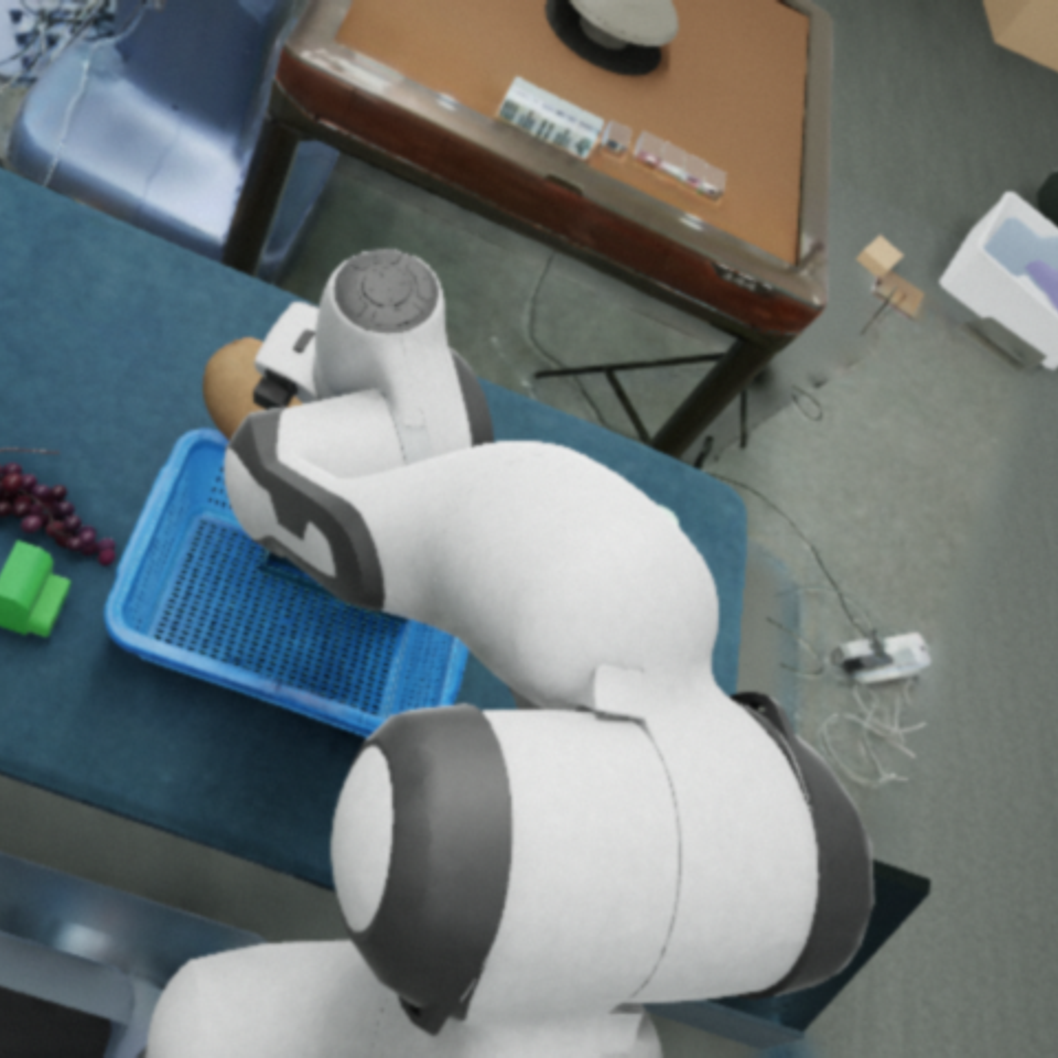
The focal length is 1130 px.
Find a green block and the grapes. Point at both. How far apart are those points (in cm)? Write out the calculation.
Green block: at (40, 591), depth ≈ 110.3 cm
Grapes: at (80, 536), depth ≈ 116.6 cm
Difference in the image plane ≈ 5.7 cm
Depth difference = 116.6 - 110.3 = 6.3 cm
Straight-line distance = sqrt(difference in the image plane^2 + depth difference^2) = sqrt(5.7^2 + 6.3^2) = 8.5 cm
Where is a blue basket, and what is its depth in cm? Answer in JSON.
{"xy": [173, 505], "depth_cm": 116.4}
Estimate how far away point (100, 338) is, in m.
1.332
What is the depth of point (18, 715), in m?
1.073
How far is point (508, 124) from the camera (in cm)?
183.0
